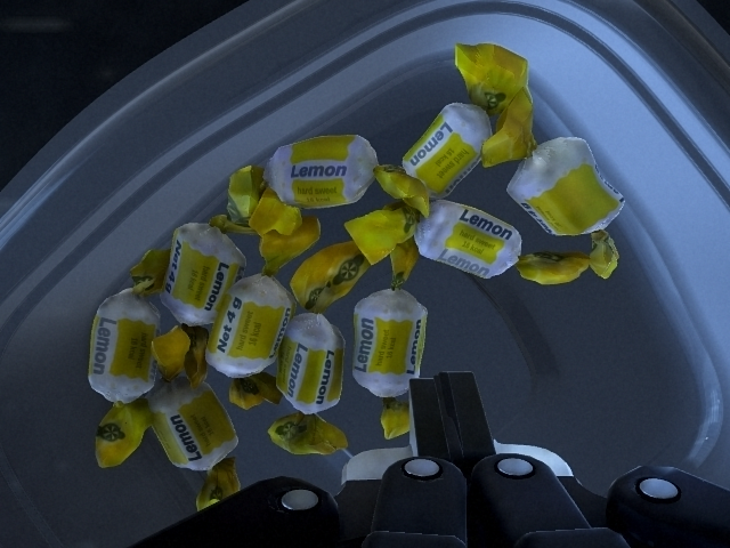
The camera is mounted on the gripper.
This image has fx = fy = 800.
Can you see whether pixel x=478, y=477 or pixel x=424, y=239 is farther from the camera? Answer in a sentence. It's pixel x=424, y=239.
How far does the camera sit from the sweet located at x=389, y=327? Tell me briefly. Maybe 18.6 cm.
What's the depth to pixel x=449, y=227? Answer in a sentence. It's roughly 17.6 cm from the lens.
Compute the depth of the candy located at x=561, y=206 in camera coordinates. Answer in a sentence. The depth is 17.3 cm.
How much is the distance from the candy located at x=561, y=206 to the sweet located at x=389, y=327? Answer in a sentence. That's roughly 4.8 cm.
depth from camera for pixel x=316, y=438
Answer in a sentence. The camera is 19.0 cm from pixel x=316, y=438.
